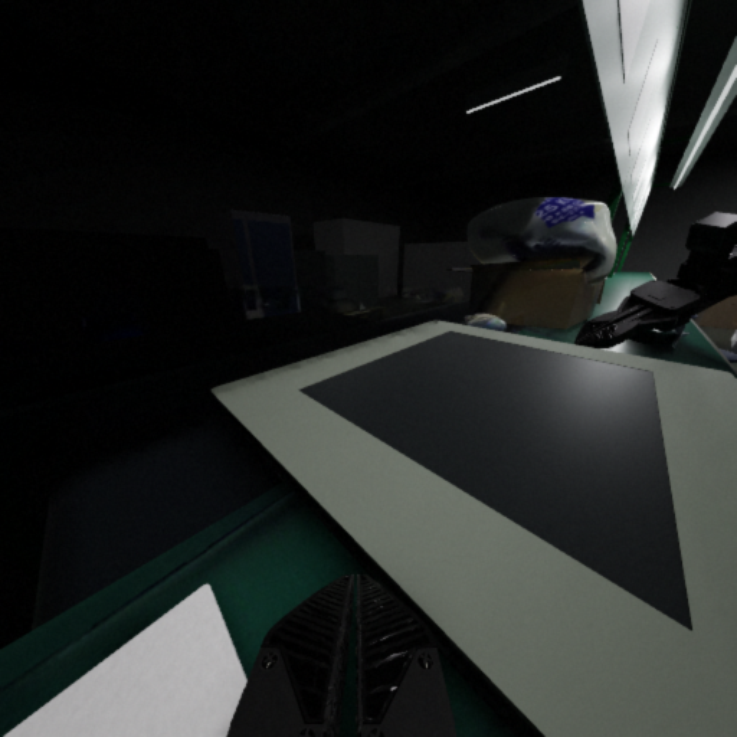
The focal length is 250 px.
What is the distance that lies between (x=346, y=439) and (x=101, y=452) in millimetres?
287

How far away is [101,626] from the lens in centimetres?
13.6

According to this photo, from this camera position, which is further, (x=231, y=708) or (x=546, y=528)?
(x=546, y=528)

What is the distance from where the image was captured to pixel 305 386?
0.319 m

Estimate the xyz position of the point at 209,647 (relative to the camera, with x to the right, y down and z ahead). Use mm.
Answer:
(-74, 130, 119)

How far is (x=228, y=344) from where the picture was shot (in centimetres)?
65.5

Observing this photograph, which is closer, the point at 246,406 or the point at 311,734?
the point at 311,734

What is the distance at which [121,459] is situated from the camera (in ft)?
0.902

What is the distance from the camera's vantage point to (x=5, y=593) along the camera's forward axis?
0.741 metres

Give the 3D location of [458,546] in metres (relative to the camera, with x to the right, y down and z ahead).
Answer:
(0.050, 0.100, 0.142)

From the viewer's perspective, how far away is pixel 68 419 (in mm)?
354

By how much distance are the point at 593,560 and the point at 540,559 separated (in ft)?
0.095

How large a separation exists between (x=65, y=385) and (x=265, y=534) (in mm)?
536

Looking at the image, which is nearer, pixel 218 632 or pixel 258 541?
pixel 218 632

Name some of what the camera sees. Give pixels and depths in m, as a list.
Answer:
- brown cardboard box (510, 282): 0.755 m

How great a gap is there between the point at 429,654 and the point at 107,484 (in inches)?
12.50

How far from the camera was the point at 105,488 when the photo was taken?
9.48 inches

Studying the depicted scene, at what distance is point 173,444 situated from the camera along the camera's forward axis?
29.9cm
